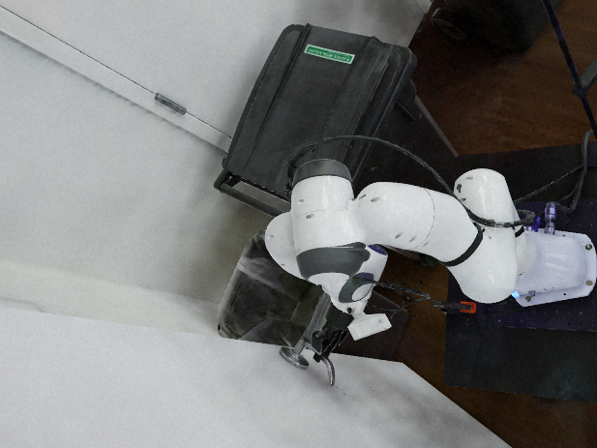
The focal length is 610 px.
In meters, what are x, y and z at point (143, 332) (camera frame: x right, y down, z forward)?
(-0.316, 0.221, 1.238)

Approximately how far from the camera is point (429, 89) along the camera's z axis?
2622 millimetres

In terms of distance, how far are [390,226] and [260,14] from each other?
4.255ft

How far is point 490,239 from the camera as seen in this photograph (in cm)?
107.8

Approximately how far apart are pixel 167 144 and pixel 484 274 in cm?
121.1

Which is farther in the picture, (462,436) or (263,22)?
(263,22)

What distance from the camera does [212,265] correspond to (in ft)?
7.68

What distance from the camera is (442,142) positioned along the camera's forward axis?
6.868ft

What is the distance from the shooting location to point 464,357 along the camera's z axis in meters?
1.49

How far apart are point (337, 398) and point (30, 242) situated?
0.97 meters

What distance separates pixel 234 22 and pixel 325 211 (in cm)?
118.2

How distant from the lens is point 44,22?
152.0cm

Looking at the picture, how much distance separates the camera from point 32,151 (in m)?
1.64

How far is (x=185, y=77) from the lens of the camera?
6.233 ft

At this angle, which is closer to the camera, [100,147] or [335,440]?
[335,440]

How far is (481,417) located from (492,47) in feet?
4.80

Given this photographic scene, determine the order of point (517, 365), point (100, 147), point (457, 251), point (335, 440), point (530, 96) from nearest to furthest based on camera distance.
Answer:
1. point (457, 251)
2. point (335, 440)
3. point (517, 365)
4. point (100, 147)
5. point (530, 96)

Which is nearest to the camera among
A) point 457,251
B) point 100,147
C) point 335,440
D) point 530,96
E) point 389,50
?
point 457,251

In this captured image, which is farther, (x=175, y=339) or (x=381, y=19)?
(x=381, y=19)

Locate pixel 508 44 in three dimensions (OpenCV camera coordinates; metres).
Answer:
(0.836, -0.712, 2.425)

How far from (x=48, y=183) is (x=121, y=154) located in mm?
236

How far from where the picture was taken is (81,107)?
5.551 feet

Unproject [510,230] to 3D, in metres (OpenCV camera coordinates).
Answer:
(0.387, 0.012, 1.110)
